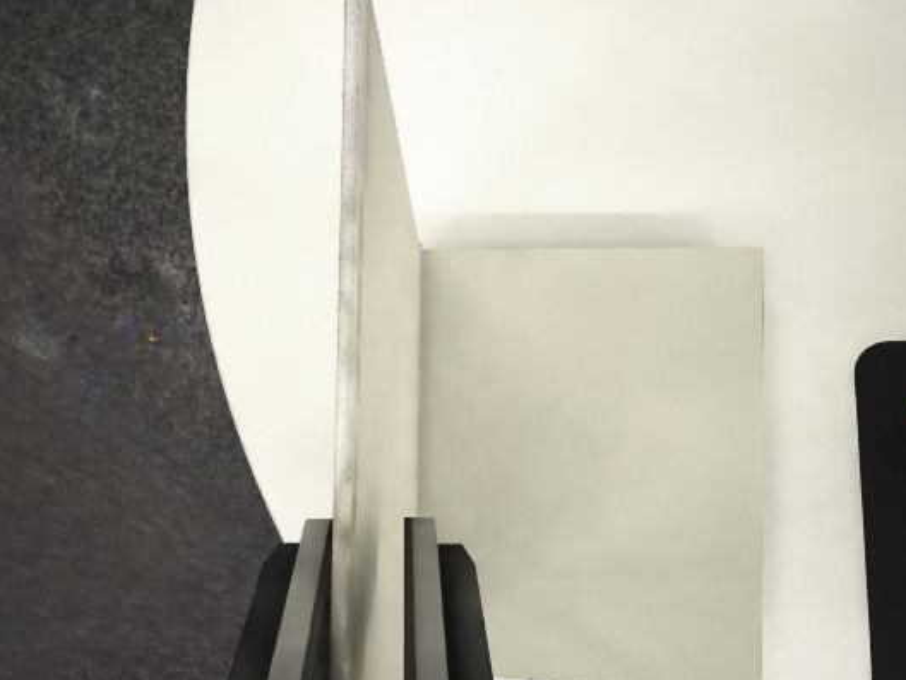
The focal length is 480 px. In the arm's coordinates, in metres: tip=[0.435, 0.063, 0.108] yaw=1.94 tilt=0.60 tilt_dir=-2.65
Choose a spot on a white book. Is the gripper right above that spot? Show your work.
White book: pixel (588, 417)
Spot straight below the gripper: (421, 442)
Offset right in the picture ≈ 0.089 m
Offset up in the picture ≈ 0.014 m
Picture right, in the arm's axes = (cos(yaw), sin(yaw)) = (cos(1.94), sin(1.94)) = (-0.361, 0.933)
Picture up, in the arm's axes = (-sin(yaw), cos(yaw)) = (-0.933, -0.361)
Move = offset right · picture right + offset up · picture up = 0.089 · (-0.361, 0.933) + 0.014 · (-0.933, -0.361) = (-0.045, 0.078) m
Goal = tip + move = (0.435, 0.063) + (-0.045, 0.078) = (0.390, 0.141) m
Length of the move = √((-0.045)² + 0.078²) = 0.090 m
Lined up (within 0.02 m)? 0.090 ≥ 0.02, so no
